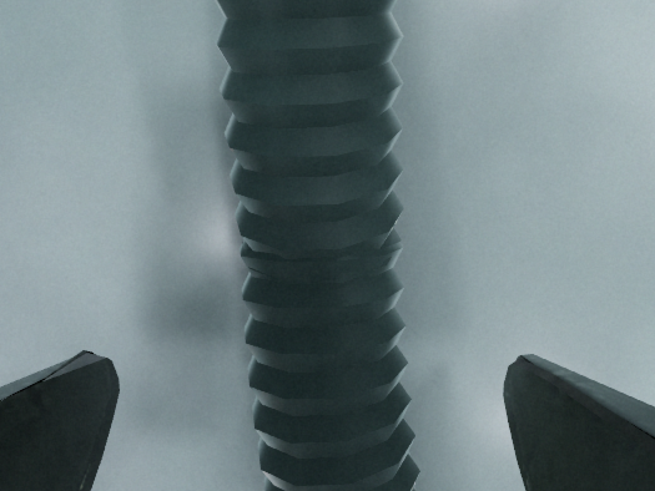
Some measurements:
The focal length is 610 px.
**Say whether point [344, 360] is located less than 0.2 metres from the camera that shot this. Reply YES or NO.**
YES

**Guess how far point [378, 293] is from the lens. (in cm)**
12.4 centimetres

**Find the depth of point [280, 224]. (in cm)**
11.7 centimetres

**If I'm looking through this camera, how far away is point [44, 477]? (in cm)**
9.7 centimetres

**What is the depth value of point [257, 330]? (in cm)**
12.9 centimetres

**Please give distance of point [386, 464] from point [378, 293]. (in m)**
0.036 metres

